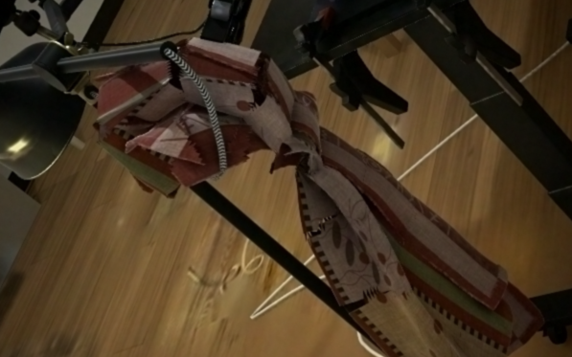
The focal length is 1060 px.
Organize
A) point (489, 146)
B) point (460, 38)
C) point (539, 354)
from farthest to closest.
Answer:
1. point (489, 146)
2. point (539, 354)
3. point (460, 38)

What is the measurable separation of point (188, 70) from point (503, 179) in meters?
1.80

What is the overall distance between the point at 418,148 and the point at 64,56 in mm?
1880

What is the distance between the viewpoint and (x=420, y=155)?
2836mm

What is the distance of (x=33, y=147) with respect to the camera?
145.2 centimetres

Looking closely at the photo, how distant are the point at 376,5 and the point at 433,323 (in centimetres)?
67.6

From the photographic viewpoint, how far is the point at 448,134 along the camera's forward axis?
9.199 ft

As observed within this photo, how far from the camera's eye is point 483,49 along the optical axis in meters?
1.47

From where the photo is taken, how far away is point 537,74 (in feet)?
8.84

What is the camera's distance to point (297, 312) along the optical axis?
277.6cm

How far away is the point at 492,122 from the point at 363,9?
0.995 ft

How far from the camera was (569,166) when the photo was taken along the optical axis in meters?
1.70

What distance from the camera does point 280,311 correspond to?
283.5 centimetres

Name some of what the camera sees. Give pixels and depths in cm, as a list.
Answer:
- black lamp stand [51,75]: 107.3 cm
- red striped cloth [412,258]: 100.2 cm

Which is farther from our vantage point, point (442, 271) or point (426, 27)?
point (426, 27)

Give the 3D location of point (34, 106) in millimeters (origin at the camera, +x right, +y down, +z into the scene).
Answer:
(-341, -98, 1439)

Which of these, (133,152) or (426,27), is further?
(426,27)

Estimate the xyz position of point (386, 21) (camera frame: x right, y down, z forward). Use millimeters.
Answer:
(141, -220, 1482)
